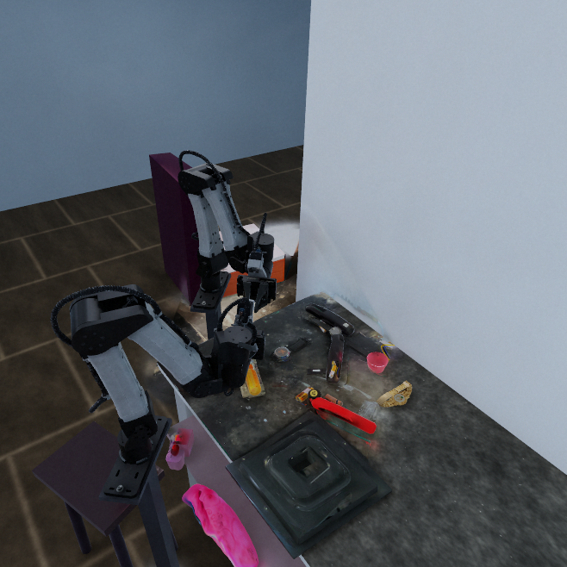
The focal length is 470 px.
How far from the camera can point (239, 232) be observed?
1.301 metres

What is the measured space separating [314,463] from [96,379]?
471 millimetres

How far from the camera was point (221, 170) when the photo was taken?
1285 millimetres

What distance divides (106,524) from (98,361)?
2.030ft

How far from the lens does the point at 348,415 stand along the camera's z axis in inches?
42.74

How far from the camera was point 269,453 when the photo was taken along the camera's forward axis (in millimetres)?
1017

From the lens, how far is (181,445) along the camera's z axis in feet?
3.978

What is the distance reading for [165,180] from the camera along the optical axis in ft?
7.993

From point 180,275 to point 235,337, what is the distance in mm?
1859

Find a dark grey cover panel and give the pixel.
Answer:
(314, 472)

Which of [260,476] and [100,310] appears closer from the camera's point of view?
[100,310]

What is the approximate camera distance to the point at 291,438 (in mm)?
1051

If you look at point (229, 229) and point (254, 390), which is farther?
point (229, 229)

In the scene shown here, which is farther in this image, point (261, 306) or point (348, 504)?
point (261, 306)

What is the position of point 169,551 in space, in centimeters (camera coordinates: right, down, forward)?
(-30.6, 72.0, 124.9)

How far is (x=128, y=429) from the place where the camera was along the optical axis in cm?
92.4

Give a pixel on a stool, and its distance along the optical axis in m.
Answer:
[91,460], 1.339 m

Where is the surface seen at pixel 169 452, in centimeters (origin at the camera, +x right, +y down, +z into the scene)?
(-29.8, 44.3, 122.3)

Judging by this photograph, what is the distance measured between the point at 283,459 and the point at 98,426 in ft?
2.362
